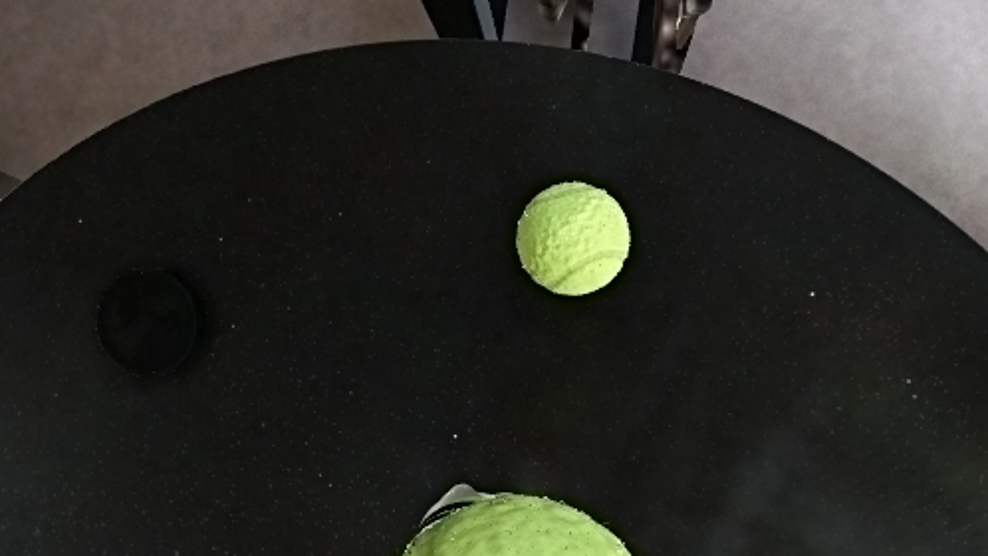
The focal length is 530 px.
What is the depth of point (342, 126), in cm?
37.5
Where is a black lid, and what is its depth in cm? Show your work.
Location: (137, 320)
Opposite edges: (95, 322), (205, 322)
Size in the image = 205 - 95 = 110 px
True size ≈ 8.1 cm
Depth = focal length × true size / size in the image = 530 × 8.1 / 110 = 39.0 cm
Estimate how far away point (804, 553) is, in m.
0.35
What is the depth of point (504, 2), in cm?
101.5
